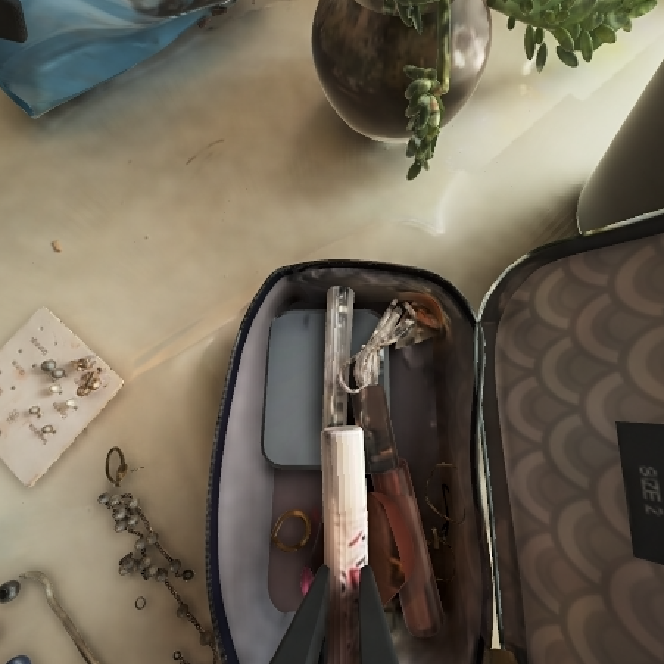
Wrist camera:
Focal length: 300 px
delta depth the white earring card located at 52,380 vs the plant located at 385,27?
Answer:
Along the viewing axis, the white earring card located at 52,380 lies beyond the plant located at 385,27 by 7.1 centimeters.
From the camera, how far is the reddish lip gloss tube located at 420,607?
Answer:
The camera sees the reddish lip gloss tube located at 420,607 at a depth of 13.8 centimeters.
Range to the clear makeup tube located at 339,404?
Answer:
Along the camera's viewing axis, the clear makeup tube located at 339,404 is 15.9 centimeters out.
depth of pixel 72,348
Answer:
Looking through the camera, pixel 72,348 is about 21.9 centimeters away.
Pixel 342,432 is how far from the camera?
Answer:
In camera coordinates, pixel 342,432 has a depth of 9.5 centimeters.
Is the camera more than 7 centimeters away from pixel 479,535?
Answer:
yes
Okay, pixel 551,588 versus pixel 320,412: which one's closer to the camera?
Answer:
Comparing pixel 551,588 and pixel 320,412, the smaller distance from the camera belongs to pixel 551,588.
